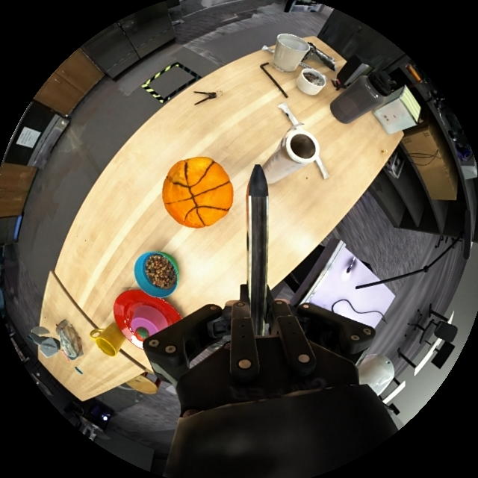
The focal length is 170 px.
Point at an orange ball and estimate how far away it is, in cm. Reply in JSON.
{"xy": [207, 199], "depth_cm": 27.9}
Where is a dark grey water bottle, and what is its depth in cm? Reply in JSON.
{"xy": [352, 99], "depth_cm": 27.7}
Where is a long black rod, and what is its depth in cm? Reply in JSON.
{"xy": [260, 236], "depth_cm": 12.5}
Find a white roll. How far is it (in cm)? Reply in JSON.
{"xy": [280, 164], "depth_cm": 25.6}
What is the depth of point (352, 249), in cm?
151.1
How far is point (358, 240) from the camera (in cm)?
150.2
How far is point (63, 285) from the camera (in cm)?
41.4
